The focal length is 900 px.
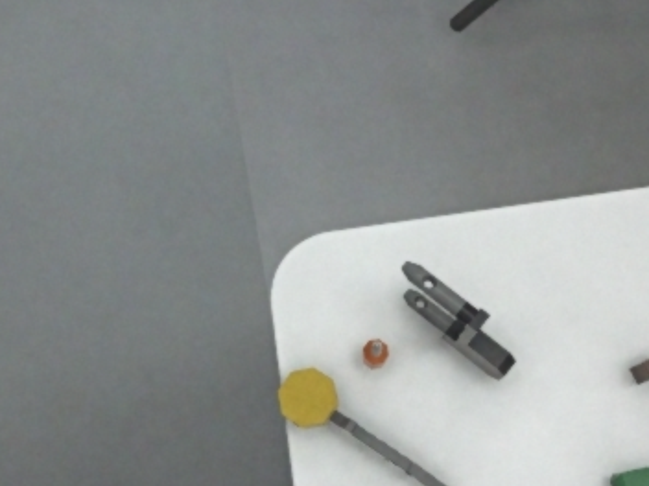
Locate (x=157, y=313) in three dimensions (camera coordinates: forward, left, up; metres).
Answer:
(1.291, 0.242, -0.103)

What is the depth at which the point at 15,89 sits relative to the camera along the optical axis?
1.398 meters

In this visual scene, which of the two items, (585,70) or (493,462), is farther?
(585,70)

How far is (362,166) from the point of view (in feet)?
4.414

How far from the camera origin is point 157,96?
1.387 meters

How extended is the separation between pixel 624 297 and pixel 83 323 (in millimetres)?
967

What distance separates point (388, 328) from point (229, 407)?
2.699ft

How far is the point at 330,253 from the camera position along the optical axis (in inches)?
18.85

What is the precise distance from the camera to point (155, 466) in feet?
4.039

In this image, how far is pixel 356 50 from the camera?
4.591 feet

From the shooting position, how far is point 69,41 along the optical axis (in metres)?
1.419

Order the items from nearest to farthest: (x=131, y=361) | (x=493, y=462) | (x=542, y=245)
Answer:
(x=493, y=462)
(x=542, y=245)
(x=131, y=361)

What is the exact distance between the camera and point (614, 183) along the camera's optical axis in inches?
52.24

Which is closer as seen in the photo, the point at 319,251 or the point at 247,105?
the point at 319,251

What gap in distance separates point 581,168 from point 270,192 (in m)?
0.461

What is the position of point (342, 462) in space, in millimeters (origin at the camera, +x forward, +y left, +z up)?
(449, -9, -110)

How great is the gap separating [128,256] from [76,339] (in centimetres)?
14.1
